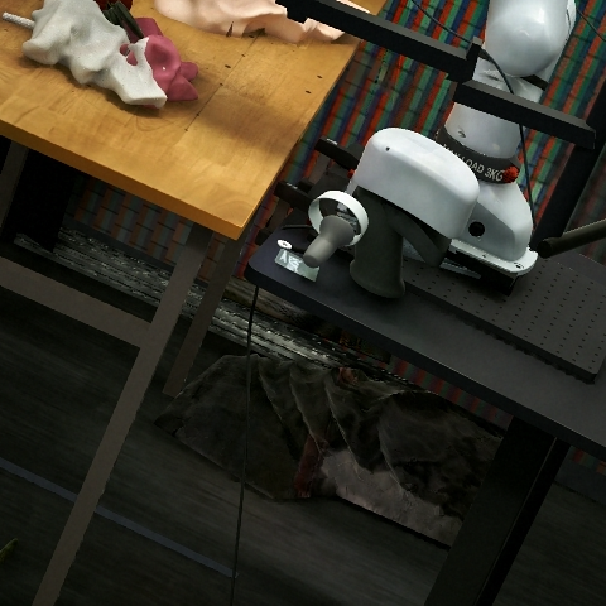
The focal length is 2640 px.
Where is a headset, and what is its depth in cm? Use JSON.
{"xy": [442, 193], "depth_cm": 365.0}
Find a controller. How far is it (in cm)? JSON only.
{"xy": [325, 243], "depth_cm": 363.4}
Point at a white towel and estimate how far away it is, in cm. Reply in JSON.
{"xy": [91, 46], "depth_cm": 377.7}
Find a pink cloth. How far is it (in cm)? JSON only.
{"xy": [160, 48], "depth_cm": 376.2}
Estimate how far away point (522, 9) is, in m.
3.685
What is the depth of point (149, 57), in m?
3.759
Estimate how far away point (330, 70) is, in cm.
418.0
